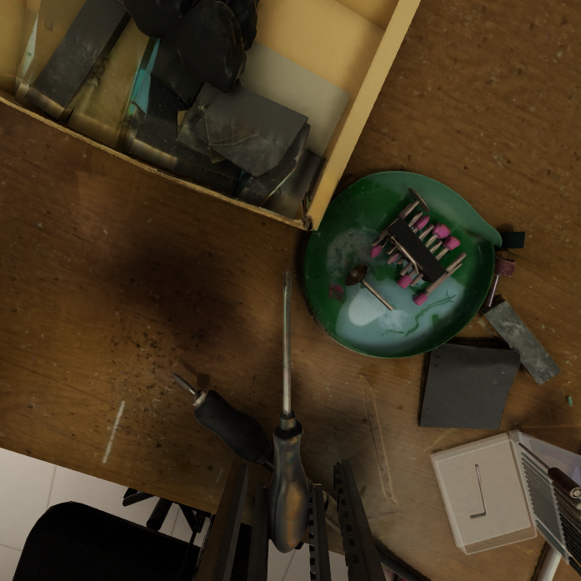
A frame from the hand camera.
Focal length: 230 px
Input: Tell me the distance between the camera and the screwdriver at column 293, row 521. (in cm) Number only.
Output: 11.1
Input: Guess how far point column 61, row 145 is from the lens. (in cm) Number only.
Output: 15.0
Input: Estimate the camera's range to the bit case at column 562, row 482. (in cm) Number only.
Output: 15.1
